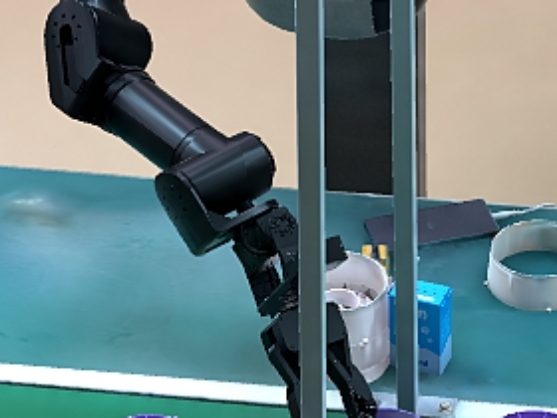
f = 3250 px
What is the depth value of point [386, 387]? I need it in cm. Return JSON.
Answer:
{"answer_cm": 381}
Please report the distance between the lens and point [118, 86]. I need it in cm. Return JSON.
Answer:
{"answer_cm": 377}
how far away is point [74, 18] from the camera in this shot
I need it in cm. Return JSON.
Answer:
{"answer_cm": 378}
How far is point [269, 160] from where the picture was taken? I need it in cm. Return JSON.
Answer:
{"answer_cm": 368}
